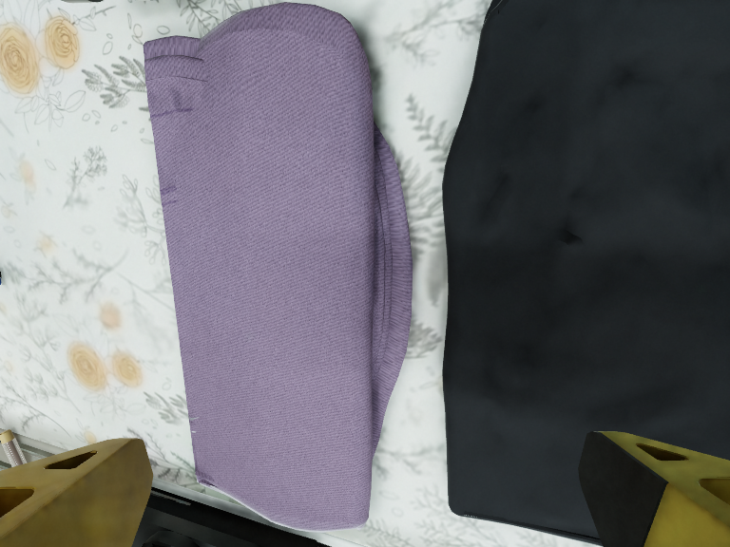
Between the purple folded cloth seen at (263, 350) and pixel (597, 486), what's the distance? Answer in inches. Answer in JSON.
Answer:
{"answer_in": 7}
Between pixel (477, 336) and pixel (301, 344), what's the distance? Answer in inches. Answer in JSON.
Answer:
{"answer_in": 3}
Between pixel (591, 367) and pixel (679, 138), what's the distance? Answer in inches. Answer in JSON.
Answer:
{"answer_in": 3}
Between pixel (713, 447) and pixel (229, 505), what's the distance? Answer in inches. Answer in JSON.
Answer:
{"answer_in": 11}
